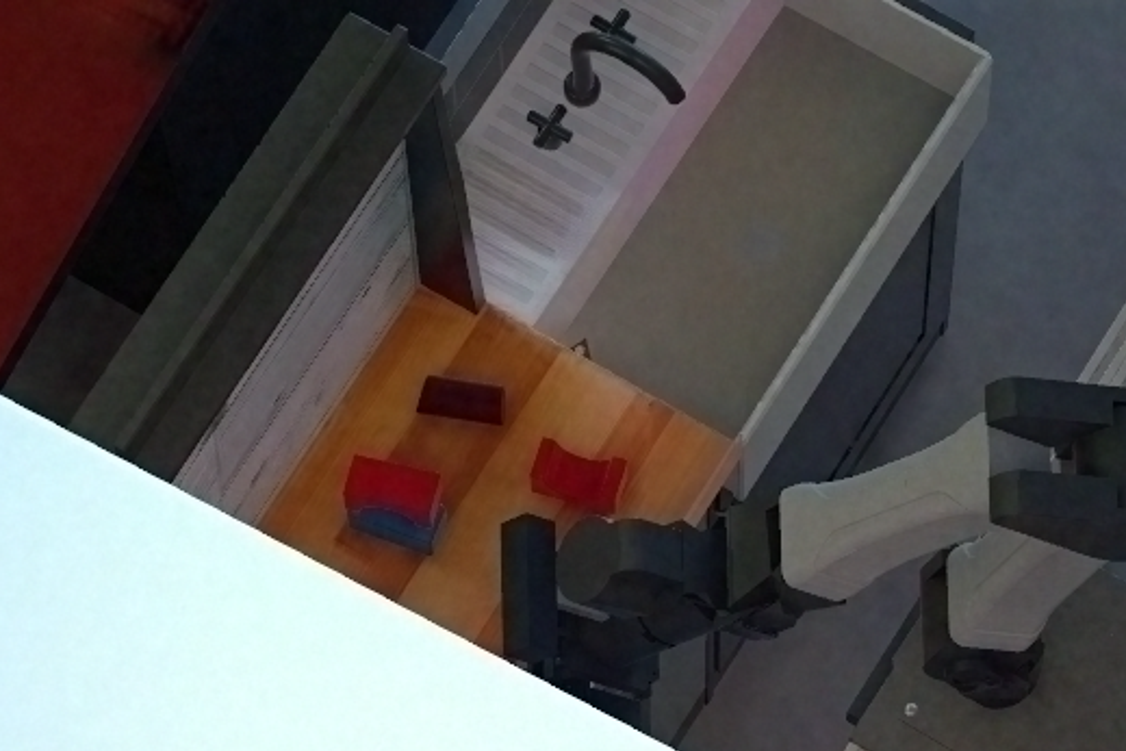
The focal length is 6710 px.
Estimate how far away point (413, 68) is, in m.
4.25
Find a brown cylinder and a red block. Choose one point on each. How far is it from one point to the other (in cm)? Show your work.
Brown cylinder: at (465, 402), depth ≈ 453.8 cm
Red block: at (413, 491), depth ≈ 448.2 cm
Offset in the image plane ≈ 7.0 cm
Depth offset = 453.8 - 448.2 = 5.6 cm
Total distance = sqrt(offset in the image plane^2 + depth offset^2) = sqrt(7.0^2 + 5.6^2) = 9.0 cm
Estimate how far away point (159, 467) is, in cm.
416.3
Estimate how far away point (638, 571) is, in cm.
419.4
